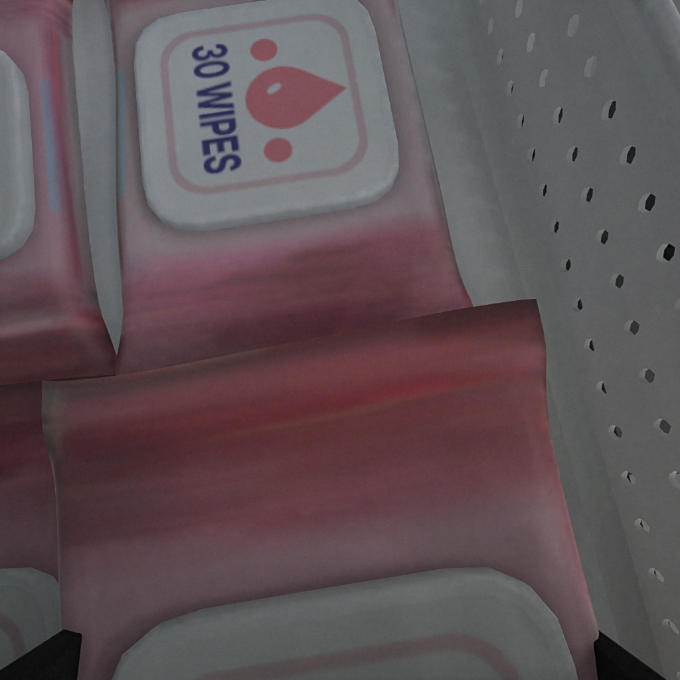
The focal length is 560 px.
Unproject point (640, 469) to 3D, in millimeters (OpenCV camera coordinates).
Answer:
(74, 32, 139)

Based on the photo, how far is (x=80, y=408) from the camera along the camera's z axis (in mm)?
109

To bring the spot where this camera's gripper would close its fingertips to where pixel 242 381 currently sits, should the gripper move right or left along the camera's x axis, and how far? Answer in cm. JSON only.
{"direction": "left", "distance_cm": 1.9}

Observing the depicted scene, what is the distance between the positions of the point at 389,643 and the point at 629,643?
0.10 metres

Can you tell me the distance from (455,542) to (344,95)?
0.12 meters

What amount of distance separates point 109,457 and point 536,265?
129 millimetres

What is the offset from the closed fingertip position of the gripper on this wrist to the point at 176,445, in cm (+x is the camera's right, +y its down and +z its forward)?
(-2.9, -3.5, 0.1)

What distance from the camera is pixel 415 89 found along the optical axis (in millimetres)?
165

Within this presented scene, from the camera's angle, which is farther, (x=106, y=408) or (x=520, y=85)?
(x=520, y=85)

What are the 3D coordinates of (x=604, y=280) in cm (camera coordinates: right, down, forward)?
(6.7, -1.5, 14.3)

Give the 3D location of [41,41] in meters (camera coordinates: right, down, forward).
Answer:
(-0.090, -0.090, 0.170)

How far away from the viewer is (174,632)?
3.26 inches

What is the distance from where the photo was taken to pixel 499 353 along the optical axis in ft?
0.35

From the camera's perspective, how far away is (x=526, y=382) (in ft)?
0.34

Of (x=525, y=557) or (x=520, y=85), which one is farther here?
(x=520, y=85)

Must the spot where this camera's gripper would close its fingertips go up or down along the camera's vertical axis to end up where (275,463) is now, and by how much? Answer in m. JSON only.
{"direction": "up", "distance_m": 0.033}

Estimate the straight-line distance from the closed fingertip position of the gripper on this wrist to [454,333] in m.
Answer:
0.06

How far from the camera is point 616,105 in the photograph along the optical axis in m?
0.13

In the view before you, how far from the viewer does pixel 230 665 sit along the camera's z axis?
0.08 m

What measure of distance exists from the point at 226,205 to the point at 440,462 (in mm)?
90

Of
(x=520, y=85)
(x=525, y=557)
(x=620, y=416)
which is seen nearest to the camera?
(x=525, y=557)

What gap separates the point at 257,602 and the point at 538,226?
0.432 ft

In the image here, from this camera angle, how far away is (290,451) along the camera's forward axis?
9.7 centimetres

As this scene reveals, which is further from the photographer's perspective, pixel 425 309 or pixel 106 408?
pixel 425 309

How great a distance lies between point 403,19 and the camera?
19.3 centimetres

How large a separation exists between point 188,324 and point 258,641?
0.09m

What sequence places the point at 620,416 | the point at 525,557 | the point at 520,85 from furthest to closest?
the point at 520,85 → the point at 620,416 → the point at 525,557
